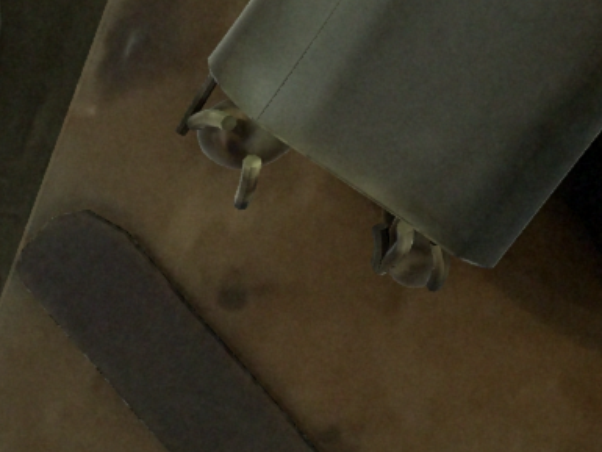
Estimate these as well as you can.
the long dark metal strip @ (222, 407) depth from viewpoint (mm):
203
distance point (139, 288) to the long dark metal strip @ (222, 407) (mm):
34
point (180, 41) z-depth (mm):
185
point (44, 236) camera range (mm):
197
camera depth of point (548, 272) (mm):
191
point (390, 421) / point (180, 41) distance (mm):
98
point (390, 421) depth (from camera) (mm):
203
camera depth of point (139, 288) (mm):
198
